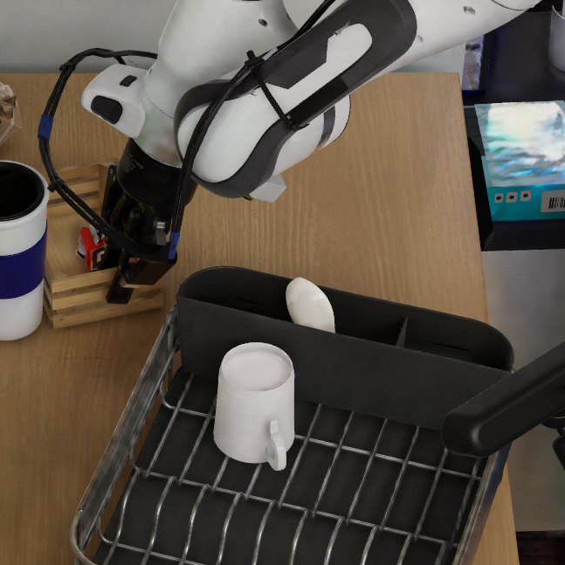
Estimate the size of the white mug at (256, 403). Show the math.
Physical size: about 10.5 cm
Edges: (251, 462), (262, 343)
Size in the image = sqrt((262 - 251)^2 + (462 - 343)^2) = 120 px
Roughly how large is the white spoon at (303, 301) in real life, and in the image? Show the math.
Physical size: about 4.2 cm
Edges: (285, 297), (331, 308)
Size in the image = sqrt((331 - 285)^2 + (308 - 297)^2) = 47 px
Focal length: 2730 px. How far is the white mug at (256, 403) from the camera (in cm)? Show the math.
Distance = focal length * physical size / size in the image = 2730 * 10.5 / 120 = 238.9 cm
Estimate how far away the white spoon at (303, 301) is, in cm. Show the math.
Distance = focal length * physical size / size in the image = 2730 * 4.2 / 47 = 244.0 cm
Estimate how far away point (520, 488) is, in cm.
326.7
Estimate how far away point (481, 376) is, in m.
2.347
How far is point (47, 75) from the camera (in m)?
2.851
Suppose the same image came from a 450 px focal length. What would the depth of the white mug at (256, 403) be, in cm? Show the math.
Distance = focal length * physical size / size in the image = 450 * 10.5 / 120 = 39.4 cm
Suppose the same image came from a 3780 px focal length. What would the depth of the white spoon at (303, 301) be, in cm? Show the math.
Distance = focal length * physical size / size in the image = 3780 * 4.2 / 47 = 337.8 cm
